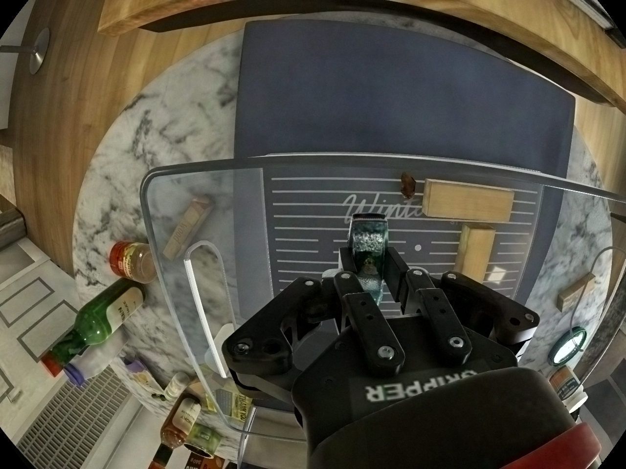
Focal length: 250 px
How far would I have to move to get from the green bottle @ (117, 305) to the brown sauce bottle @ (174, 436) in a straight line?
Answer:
10.0 inches
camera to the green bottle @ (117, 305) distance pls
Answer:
9.2 inches
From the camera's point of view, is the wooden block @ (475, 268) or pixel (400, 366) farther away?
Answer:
the wooden block @ (475, 268)
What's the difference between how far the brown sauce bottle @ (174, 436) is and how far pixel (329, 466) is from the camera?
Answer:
9.7 inches
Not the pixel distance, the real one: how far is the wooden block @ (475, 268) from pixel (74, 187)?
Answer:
75.9 inches
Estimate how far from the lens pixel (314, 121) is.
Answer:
6.7 inches
